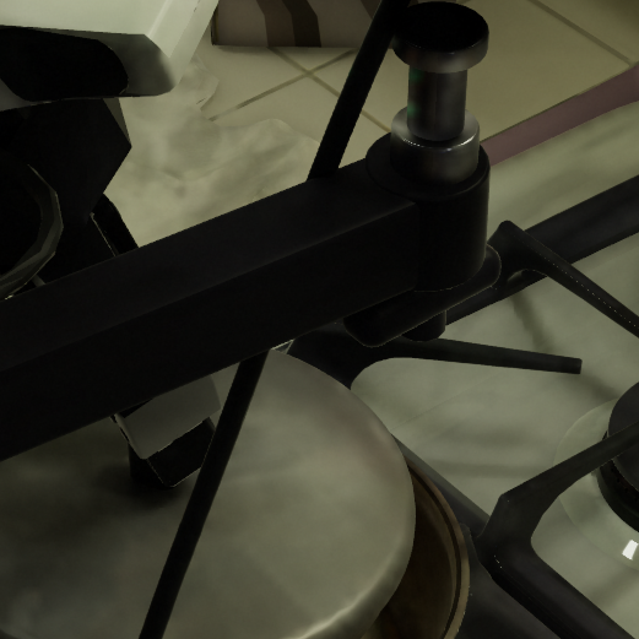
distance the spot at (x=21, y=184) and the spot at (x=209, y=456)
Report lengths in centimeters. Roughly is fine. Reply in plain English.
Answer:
Straight-line distance, the spot at (x=21, y=184) to the spot at (x=209, y=456): 12 cm.
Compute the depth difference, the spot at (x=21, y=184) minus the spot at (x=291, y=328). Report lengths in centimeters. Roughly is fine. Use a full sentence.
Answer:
The offset in depth of the spot at (x=21, y=184) relative to the spot at (x=291, y=328) is 13 cm.
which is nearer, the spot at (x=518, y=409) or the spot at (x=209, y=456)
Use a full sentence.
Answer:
The spot at (x=518, y=409) and the spot at (x=209, y=456) differ in depth, and the closer of them is the spot at (x=209, y=456).
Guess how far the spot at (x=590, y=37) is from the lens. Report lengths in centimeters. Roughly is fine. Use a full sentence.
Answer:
Along the camera's viewing axis, the spot at (x=590, y=37) is 116 cm out.
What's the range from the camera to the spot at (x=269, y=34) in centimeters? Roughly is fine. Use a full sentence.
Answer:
The distance between the lens and the spot at (x=269, y=34) is 114 cm.
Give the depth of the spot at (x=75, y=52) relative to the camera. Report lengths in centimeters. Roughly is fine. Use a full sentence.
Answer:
From the viewpoint of this photo, the spot at (x=75, y=52) is 60 cm away.
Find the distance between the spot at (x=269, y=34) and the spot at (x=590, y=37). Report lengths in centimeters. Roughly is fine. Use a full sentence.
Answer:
Going straight from the spot at (x=269, y=34) to the spot at (x=590, y=37) covers 14 cm.
